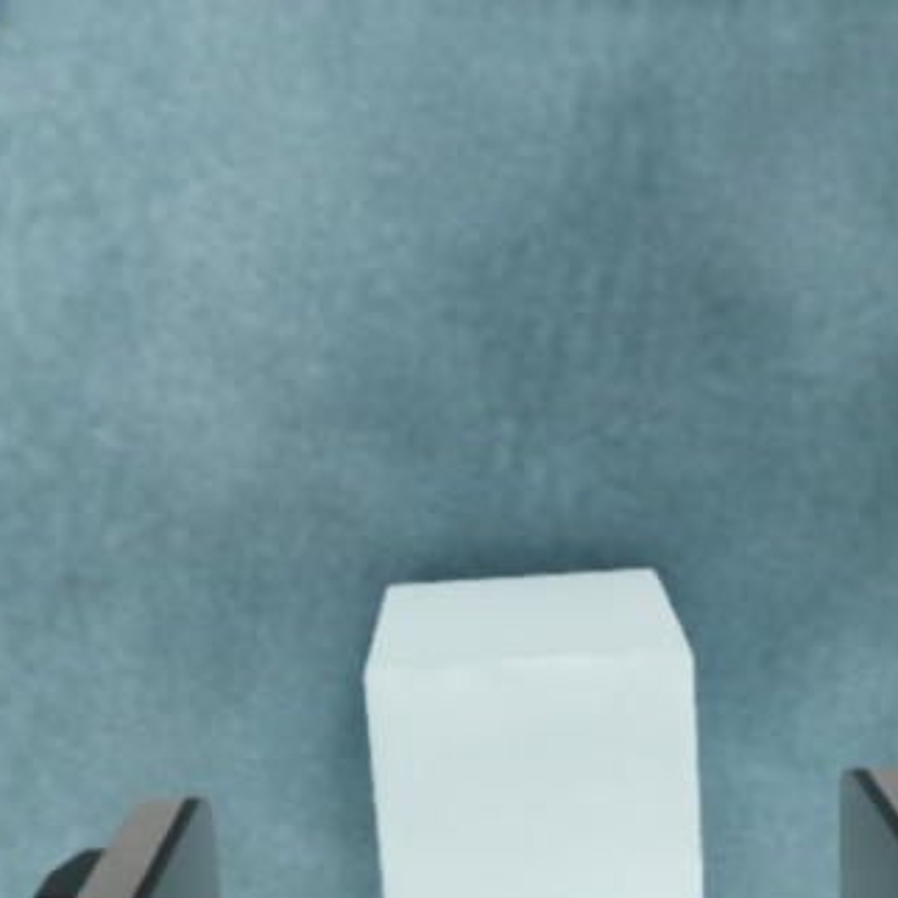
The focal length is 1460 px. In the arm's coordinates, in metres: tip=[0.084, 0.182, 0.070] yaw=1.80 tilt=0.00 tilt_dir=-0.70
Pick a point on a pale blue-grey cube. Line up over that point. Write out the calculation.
Pale blue-grey cube: pixel (592, 807)
Where the gripper would land: (523, 819)
Error right in the image ≈ 0.007 m
Error up in the image ≈ 0.001 m
Image right, in the arm's axes = (cos(yaw), sin(yaw)) = (cos(1.80), sin(1.80)) = (-0.227, 0.974)
Image up, in the arm's axes = (-sin(yaw), cos(yaw)) = (-0.974, -0.227)
Move = error right × image right + error up × image up = 0.007 × (-0.227, 0.974) + 0.001 × (-0.974, -0.227) = (-0.003, 0.007) m
Goal = tip + move = (0.084, 0.182) + (-0.003, 0.007) = (0.081, 0.189) m
Distance to move = √((-0.003)² + 0.007²) = 0.008 m
Lined up before moving (within 0.02 m)? 0.008 < 0.02, so yes
